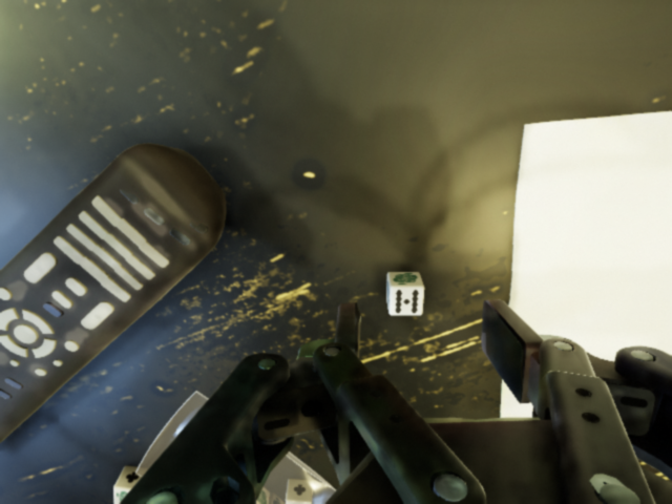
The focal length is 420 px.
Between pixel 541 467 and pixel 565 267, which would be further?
pixel 565 267

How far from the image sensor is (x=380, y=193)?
0.629ft

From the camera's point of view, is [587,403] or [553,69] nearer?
[587,403]

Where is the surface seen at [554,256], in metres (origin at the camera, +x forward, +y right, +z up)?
(0.201, 0.105, -0.002)

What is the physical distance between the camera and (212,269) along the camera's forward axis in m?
0.208

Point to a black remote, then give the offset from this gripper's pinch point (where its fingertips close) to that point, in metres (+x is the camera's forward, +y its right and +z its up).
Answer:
[110,252], offset (0.002, -0.125, 0.027)

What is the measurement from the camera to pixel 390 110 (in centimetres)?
17.8

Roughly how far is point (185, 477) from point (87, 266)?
12.8 cm

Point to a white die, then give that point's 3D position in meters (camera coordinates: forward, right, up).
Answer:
[401, 290], at (0.193, 0.030, -0.018)

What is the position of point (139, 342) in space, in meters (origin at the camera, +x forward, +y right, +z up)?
(0.226, -0.106, -0.049)

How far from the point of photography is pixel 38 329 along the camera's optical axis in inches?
7.45

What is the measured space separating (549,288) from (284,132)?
14.8cm

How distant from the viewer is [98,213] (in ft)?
0.540

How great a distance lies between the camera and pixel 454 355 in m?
0.227

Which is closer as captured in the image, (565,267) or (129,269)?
(129,269)

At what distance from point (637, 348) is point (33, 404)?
25.9cm

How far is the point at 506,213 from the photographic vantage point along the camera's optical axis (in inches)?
7.67

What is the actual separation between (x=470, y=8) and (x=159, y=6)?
12.1 centimetres

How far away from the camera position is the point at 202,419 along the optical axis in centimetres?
9.3
